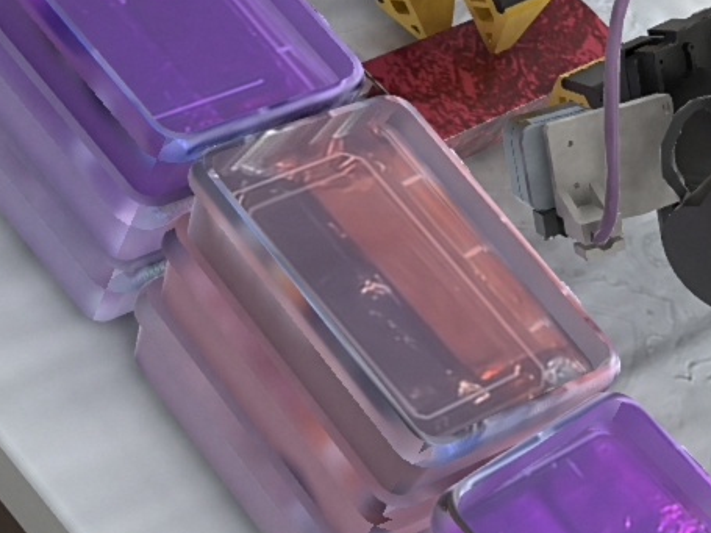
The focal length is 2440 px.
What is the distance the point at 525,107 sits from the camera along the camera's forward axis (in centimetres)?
121.9

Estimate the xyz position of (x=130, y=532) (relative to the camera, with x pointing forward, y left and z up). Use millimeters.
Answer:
(1003, 90, -107)

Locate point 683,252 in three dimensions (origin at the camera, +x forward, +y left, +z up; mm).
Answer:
(1051, -142, 6)

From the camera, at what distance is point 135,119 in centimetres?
98.2

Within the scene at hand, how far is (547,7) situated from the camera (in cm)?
127.1

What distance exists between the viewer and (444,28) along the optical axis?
4.133ft

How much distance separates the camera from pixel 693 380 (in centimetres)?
117.2

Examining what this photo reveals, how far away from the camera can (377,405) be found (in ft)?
3.04

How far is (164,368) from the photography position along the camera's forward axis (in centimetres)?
104.0

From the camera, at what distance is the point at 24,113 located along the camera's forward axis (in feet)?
3.44

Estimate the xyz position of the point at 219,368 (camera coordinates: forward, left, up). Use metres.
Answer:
(1.013, 0.055, -0.042)

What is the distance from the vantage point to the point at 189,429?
1.04 metres
